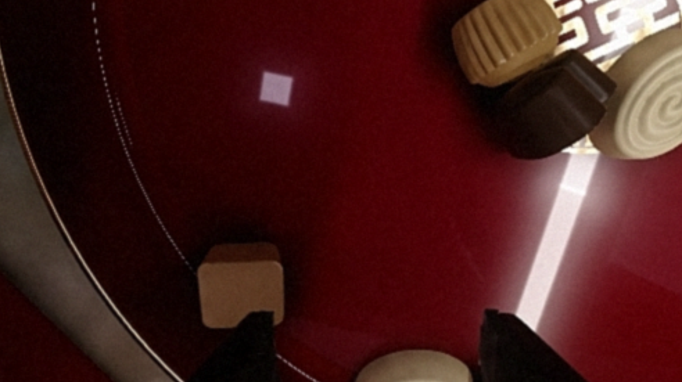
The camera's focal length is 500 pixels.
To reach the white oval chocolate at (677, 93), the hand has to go right.
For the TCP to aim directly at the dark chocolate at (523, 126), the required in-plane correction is 3.5 cm to the right and 2.0 cm up.
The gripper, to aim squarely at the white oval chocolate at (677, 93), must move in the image up.
